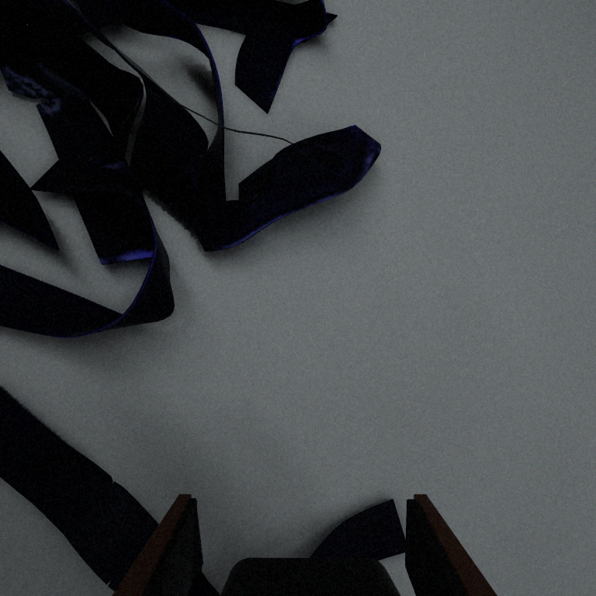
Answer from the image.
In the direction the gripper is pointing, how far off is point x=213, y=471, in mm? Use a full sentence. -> The gripper's remaining advance to be level with point x=213, y=471 is 112 millimeters.
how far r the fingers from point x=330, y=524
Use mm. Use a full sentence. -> Measured at the fingertips, my distance to point x=330, y=524 is 156 millimeters.
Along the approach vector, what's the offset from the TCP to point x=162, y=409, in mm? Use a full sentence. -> Looking down the gripper's axis, the fingertips are behind point x=162, y=409 by 114 millimeters.
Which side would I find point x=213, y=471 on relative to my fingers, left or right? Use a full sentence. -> Point x=213, y=471 lies to the gripper's left.
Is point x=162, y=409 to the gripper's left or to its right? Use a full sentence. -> Compared with the jaws, point x=162, y=409 is off to the left.
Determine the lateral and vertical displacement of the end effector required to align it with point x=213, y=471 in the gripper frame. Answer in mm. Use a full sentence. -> Aligning the claw with point x=213, y=471 in the gripper's frame takes 63 millimeters left and 52 millimeters down.
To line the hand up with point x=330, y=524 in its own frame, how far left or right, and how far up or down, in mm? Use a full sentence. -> To center point x=330, y=524 on the tool axis, the gripper moves 23 millimeters right and 98 millimeters down.
